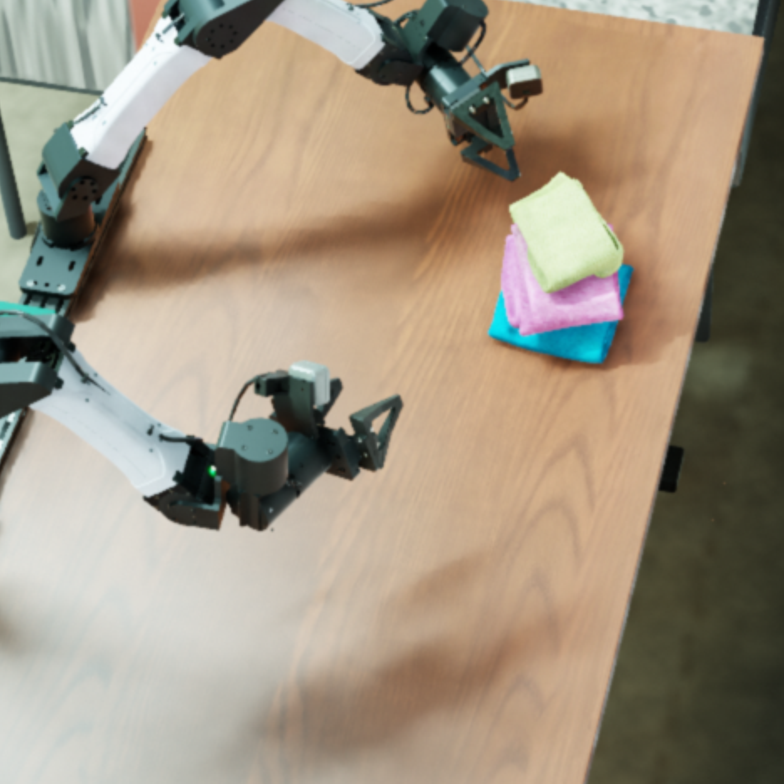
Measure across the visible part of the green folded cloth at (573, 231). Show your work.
True size ≈ 10.0 cm
Edge pixels: (529, 261), (599, 214)
Size in pixels = √((599 − 529)² + (261 − 214)²) = 84 px
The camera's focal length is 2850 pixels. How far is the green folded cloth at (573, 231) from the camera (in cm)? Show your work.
Distance from the camera = focal length × true size ÷ size in pixels = 2850 × 10.0 ÷ 84 = 339.3 cm
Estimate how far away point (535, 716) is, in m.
3.079
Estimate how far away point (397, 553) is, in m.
3.216
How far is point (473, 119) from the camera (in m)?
3.419
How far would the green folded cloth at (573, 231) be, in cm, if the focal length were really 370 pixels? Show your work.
Distance from the camera = focal length × true size ÷ size in pixels = 370 × 10.0 ÷ 84 = 44.0 cm
